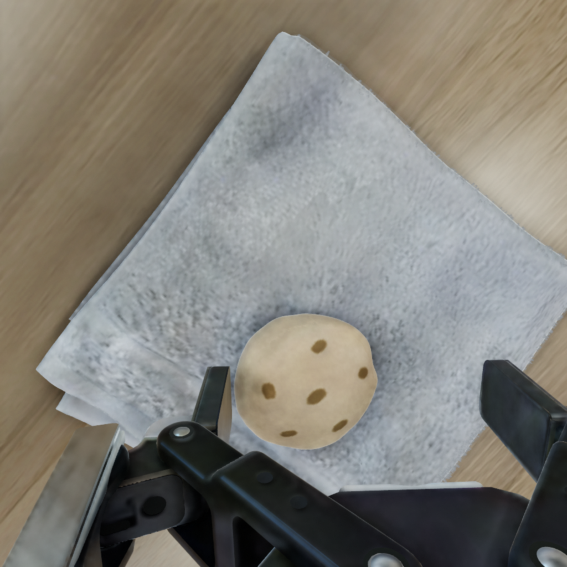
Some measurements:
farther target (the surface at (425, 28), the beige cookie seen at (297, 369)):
the surface at (425, 28)
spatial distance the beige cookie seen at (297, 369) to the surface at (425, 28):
152 millimeters
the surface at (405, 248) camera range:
178 millimeters
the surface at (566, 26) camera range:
191 millimeters
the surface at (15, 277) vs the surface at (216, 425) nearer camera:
the surface at (216, 425)
